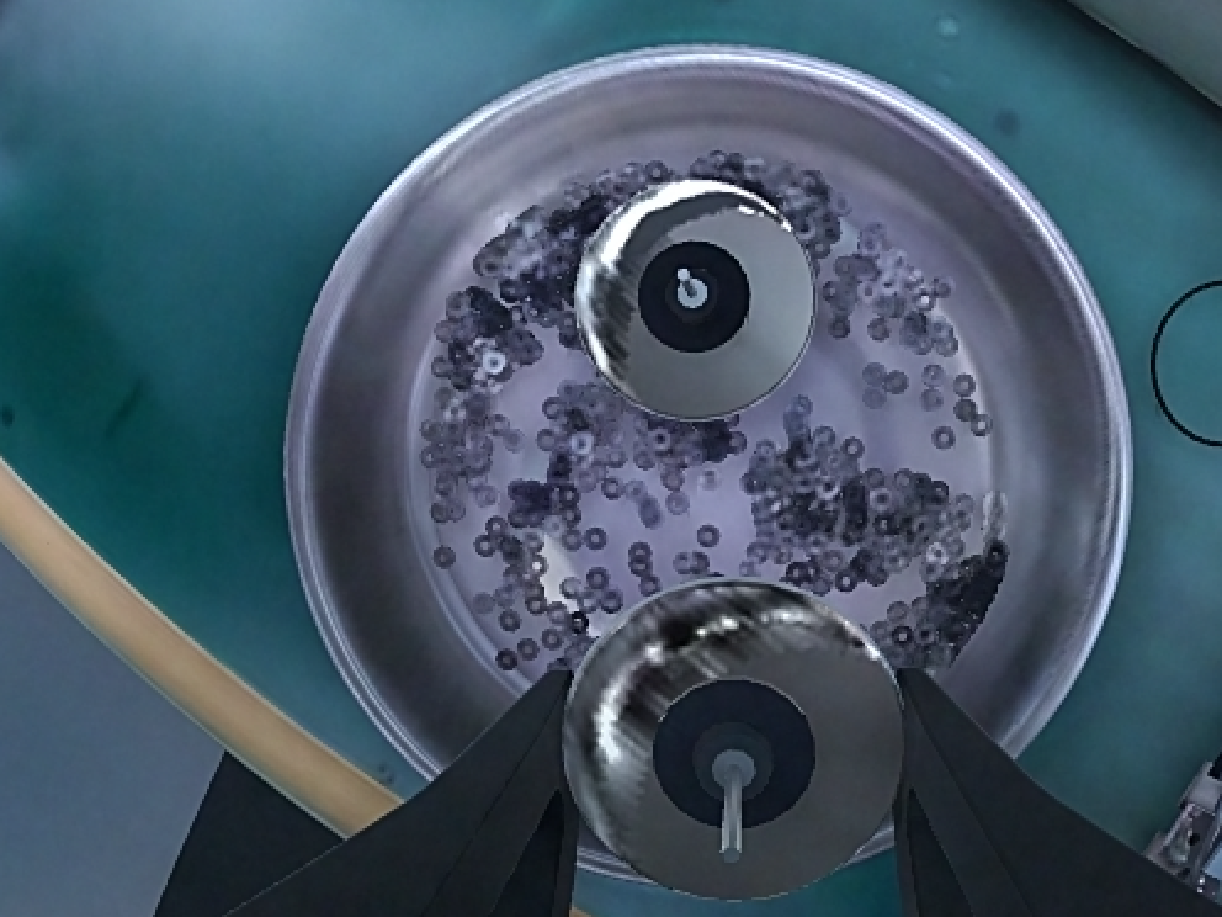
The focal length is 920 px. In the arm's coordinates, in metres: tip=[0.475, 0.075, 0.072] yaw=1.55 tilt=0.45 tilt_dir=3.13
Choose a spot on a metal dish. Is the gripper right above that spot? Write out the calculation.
Metal dish: pixel (863, 136)
Where the gripper would land: (738, 627)
Gap right in the image ≈ 0.020 m
Gap up in the image ≈ 0.078 m
Image right, in the arm's axes = (cos(yaw), sin(yaw)) = (cos(1.55), sin(1.55)) = (0.021, 1.000)
Image up, in the arm's axes = (-sin(yaw), cos(yaw)) = (-1.000, 0.021)
Move = gap right × image right + gap up × image up = 0.020 × (0.021, 1.000) + 0.078 × (-1.000, 0.021) = (-0.078, 0.022) m
New position = tip + move = (0.475, 0.075) + (-0.078, 0.022) = (0.397, 0.097) m
Length of the move = √((-0.078)² + 0.022²) = 0.081 m
Lined up (within 0.02 m)? 0.081 ≥ 0.02, so no
